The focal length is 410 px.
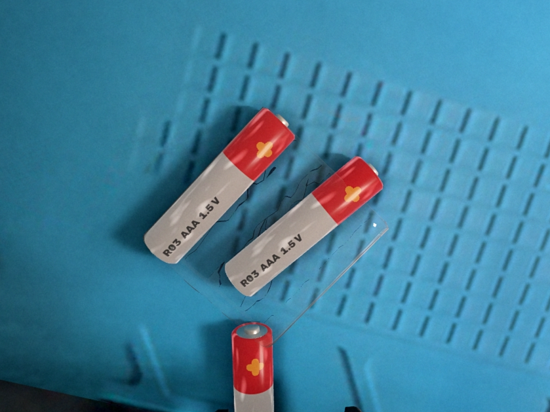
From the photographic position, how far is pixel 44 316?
0.11 m

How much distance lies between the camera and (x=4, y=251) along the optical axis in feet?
0.35

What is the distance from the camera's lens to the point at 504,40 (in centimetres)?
10.0

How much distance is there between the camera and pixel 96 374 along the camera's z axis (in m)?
0.11

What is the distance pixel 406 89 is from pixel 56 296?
104 mm

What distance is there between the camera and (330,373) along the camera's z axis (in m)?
0.12

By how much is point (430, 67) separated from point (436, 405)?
0.09 metres

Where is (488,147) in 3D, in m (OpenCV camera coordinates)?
(0.055, -0.015, 0.104)

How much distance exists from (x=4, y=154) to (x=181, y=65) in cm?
4.9

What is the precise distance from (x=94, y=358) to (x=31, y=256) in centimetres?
3.2

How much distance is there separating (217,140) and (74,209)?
4.0 cm

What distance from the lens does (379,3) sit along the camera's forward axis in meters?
0.10

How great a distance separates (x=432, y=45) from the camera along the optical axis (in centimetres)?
10.0

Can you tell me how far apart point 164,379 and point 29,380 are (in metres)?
0.04

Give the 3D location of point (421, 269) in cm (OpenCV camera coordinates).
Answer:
(3.9, 1.7, 11.0)

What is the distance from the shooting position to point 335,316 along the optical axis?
0.367 feet

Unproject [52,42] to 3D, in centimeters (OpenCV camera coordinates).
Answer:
(-5.2, -3.9, 10.0)

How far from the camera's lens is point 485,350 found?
0.374 feet
